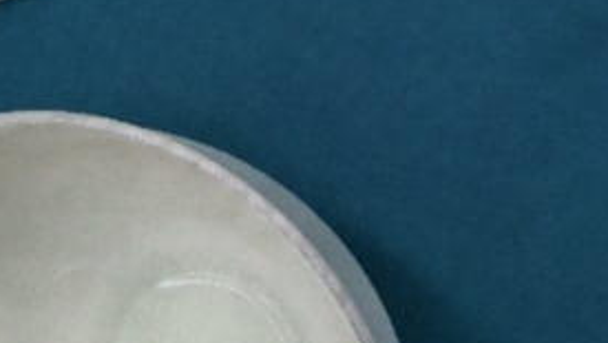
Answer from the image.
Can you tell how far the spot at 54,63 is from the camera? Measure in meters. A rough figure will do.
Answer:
0.22 meters
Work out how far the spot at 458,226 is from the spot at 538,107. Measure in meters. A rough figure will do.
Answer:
0.03 meters
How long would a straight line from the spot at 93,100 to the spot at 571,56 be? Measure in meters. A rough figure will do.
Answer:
0.11 meters
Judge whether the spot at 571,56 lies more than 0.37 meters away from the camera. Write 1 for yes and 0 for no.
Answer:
0
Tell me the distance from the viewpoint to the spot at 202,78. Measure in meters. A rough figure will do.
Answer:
0.21 meters
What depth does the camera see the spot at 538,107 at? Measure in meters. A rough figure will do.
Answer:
0.19 meters
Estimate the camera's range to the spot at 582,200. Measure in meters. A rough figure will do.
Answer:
0.19 meters
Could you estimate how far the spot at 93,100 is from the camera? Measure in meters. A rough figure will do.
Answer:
0.22 meters
